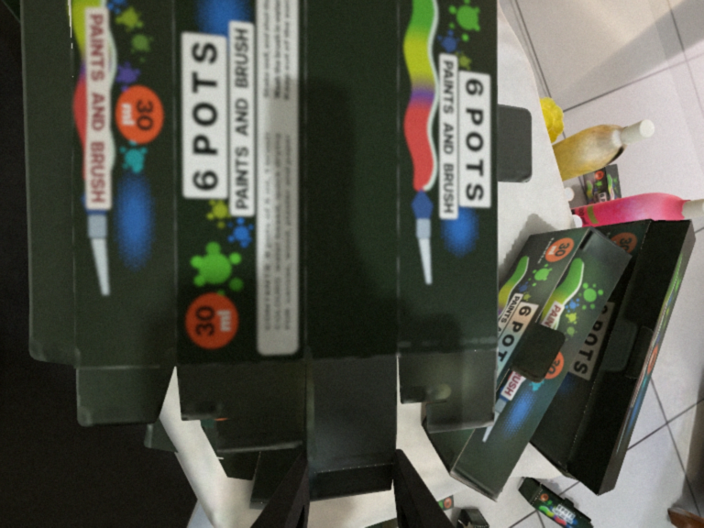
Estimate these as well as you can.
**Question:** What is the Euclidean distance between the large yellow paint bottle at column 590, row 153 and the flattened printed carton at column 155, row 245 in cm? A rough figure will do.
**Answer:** 53

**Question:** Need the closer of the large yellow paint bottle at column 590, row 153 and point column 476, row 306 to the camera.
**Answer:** point column 476, row 306

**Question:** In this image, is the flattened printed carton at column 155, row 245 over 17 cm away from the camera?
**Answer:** No.

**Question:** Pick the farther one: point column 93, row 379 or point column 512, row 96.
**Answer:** point column 512, row 96

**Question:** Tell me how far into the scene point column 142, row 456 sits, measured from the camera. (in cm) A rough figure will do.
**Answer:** 20

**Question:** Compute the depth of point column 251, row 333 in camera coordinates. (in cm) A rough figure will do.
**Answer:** 8

